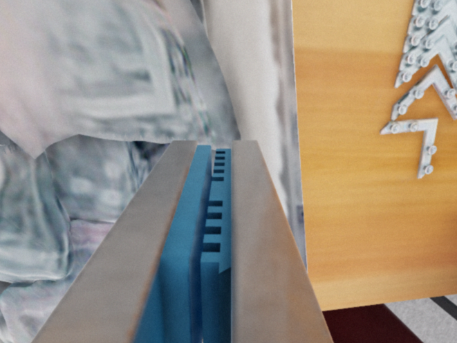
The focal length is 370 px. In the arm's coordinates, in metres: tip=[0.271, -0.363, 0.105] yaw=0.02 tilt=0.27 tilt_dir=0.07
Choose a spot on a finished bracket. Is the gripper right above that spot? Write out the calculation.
Finished bracket: at (446, 57)
Spot straight below the gripper: (175, 126)
Gap right in the picture ≈ 0.179 m
Gap up in the picture ≈ 0.023 m
Picture right, in the arm's axes = (cos(yaw), sin(yaw)) = (cos(0.02), sin(0.02)) = (1.000, 0.020)
Picture up, in the arm's axes = (-sin(yaw), cos(yaw)) = (-0.020, 1.000)
Move = gap right × picture right + gap up × picture up = 0.179 × (1.000, 0.020) + 0.023 × (-0.020, 1.000) = (0.179, 0.027) m
Goal = tip + move = (0.271, -0.363) + (0.179, 0.027) = (0.450, -0.336) m
Distance to move = √(0.179² + 0.027²) = 0.181 m
Lined up (within 0.02 m)? 0.181 ≥ 0.02, so no
